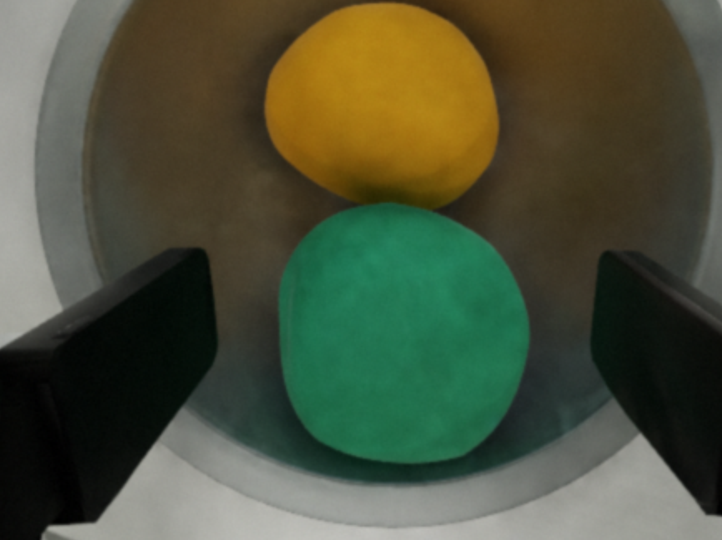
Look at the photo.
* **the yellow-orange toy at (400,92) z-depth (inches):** 4
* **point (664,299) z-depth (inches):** 2
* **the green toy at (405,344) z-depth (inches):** 4
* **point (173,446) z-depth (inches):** 5
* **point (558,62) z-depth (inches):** 5
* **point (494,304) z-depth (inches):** 4
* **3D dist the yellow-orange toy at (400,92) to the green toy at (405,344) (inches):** 2
